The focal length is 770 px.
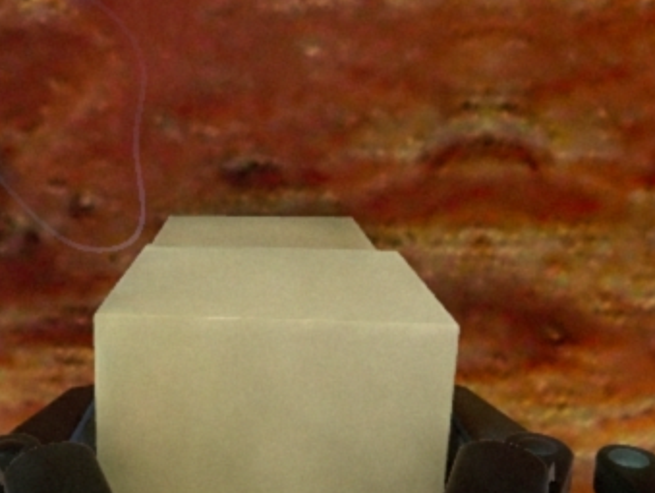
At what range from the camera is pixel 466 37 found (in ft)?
0.802

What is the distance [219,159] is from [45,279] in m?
0.070

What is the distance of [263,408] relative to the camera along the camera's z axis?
12.9cm

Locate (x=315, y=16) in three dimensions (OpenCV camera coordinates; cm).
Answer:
(-0.4, -7.1, 23.9)

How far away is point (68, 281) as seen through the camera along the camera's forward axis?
24.8 centimetres

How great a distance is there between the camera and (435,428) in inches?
5.20

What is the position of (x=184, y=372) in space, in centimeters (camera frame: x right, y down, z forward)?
(-2.4, 2.1, 12.6)

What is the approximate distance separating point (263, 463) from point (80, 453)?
48mm

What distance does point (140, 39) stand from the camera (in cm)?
23.5

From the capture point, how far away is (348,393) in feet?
0.425

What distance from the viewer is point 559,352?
0.269 metres

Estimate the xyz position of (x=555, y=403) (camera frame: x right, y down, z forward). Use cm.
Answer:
(7.8, 5.4, 27.2)

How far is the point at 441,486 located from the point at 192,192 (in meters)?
0.141

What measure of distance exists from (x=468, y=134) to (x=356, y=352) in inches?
5.48

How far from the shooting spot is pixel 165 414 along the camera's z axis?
128 millimetres

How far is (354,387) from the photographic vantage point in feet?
0.424
